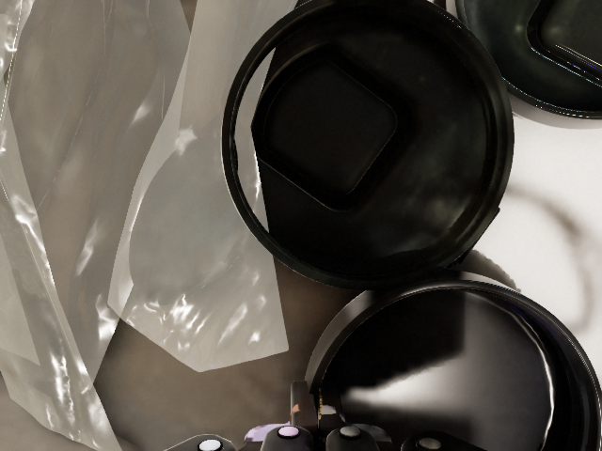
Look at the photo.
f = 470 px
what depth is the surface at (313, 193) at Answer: 17 cm or so.
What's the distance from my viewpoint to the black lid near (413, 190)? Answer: Somewhere near 16 cm.
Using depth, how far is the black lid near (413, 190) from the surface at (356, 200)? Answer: Estimated: 2 cm.
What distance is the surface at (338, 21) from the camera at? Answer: About 16 cm from the camera.
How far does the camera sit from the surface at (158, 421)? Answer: The depth is 18 cm.
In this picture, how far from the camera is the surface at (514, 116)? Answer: 18 cm.
